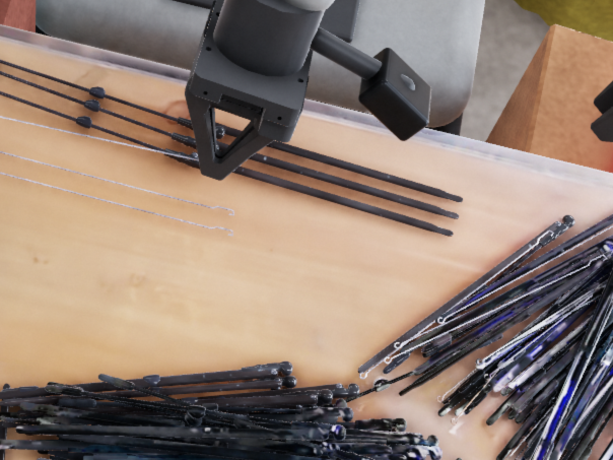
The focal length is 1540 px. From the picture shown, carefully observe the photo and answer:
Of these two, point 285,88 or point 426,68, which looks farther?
point 426,68

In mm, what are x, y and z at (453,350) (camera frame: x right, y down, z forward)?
(95, 78, 993)

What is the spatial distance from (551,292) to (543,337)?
0.032 metres

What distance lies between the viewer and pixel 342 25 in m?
1.575

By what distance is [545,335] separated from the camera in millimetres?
1009

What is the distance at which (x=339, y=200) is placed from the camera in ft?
3.371

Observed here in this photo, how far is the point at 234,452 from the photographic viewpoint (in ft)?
2.963

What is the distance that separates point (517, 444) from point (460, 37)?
71.5cm

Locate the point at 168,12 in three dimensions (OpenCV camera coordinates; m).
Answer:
(-0.140, -0.220, 1.560)

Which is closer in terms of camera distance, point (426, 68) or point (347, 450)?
point (347, 450)

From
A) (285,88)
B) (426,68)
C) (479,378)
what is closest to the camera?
(285,88)

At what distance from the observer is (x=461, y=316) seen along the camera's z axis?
3.286 feet

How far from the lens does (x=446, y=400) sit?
3.204 feet

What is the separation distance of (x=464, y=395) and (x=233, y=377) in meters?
0.148

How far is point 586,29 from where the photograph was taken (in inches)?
73.05

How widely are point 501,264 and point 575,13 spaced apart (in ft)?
2.864

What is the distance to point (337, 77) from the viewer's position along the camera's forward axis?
1577 mm

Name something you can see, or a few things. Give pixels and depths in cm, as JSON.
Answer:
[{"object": "finished rib", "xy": [520, 316], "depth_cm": 101.0}, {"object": "long black rod", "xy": [436, 211], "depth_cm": 103.7}]
